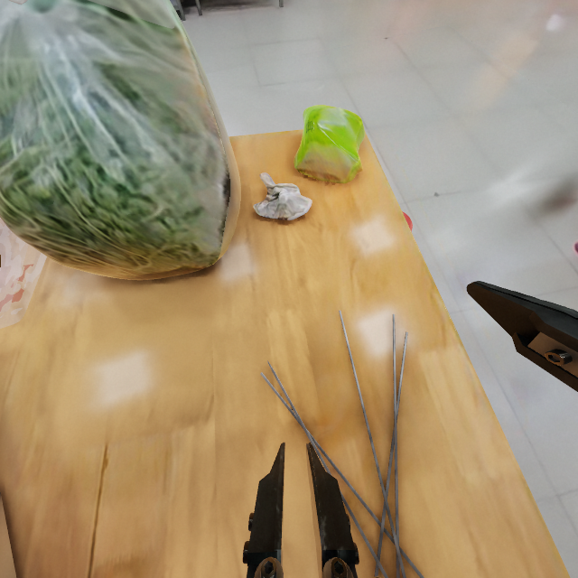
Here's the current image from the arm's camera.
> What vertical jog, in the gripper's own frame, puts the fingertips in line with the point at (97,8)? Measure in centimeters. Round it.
Up: 34cm
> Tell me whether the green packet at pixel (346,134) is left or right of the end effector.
Right
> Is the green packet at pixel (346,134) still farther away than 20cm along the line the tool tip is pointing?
No
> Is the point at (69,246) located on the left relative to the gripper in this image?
Yes
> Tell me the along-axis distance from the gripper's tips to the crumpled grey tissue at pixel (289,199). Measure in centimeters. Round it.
11cm
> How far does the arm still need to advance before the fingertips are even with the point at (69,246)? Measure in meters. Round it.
0.02m
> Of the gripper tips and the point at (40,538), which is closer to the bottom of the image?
The point at (40,538)
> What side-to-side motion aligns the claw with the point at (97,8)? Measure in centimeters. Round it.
Left: 16cm
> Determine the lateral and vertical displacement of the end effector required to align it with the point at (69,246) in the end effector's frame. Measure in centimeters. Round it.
Left: 19cm, up: 15cm
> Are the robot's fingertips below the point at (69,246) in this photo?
Yes
